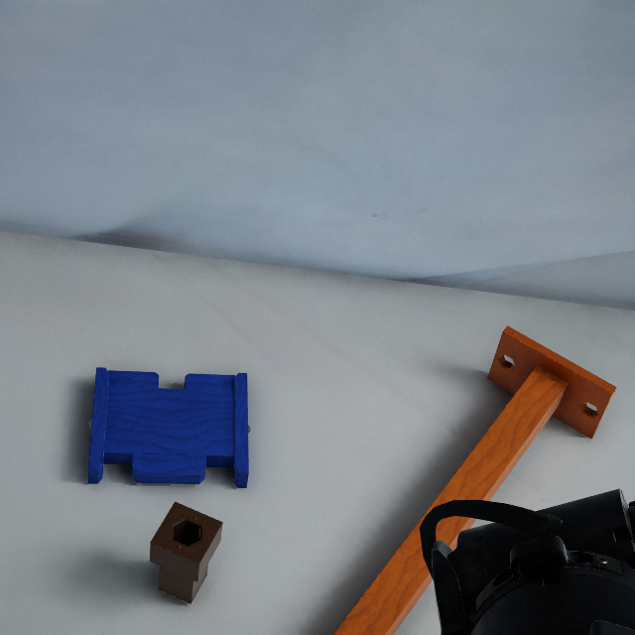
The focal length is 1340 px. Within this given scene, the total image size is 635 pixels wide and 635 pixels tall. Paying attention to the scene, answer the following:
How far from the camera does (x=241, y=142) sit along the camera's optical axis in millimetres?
728

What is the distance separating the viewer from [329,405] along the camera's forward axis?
2.501 feet

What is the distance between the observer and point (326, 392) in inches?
30.25

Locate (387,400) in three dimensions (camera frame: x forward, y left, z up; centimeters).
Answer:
(77.0, -4.0, -4.8)

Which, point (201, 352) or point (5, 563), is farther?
point (201, 352)

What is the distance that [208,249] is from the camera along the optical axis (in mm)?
838

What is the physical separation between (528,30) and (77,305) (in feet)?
1.025

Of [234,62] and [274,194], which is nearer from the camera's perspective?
[234,62]

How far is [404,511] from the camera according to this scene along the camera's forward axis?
721 mm

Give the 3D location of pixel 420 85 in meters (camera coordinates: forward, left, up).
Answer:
(0.674, -0.052, 0.117)

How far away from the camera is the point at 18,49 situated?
0.697 meters

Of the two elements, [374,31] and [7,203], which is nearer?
[374,31]

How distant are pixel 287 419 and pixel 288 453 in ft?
0.078

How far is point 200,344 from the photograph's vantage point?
0.780 meters

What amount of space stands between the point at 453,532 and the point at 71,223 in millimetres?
313

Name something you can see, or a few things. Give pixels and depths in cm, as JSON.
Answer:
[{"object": "dark brown block", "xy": [179, 564], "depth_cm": 63.5}, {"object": "post", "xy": [487, 469], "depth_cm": 70.6}, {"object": "blue block", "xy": [173, 442], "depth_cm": 71.6}]

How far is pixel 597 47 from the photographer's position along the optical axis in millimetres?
649

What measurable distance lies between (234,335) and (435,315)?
12.5 cm
